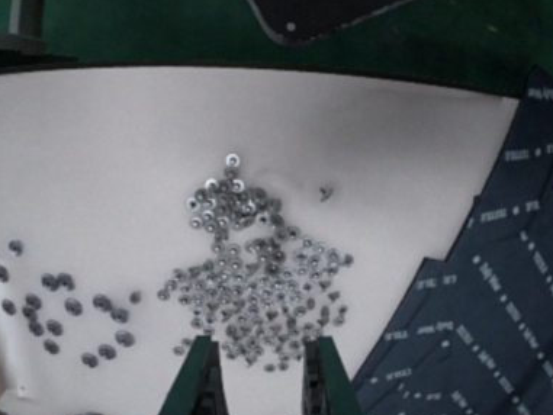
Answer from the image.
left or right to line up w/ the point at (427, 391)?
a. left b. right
b. right
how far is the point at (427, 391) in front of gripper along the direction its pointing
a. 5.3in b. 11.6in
a. 5.3in
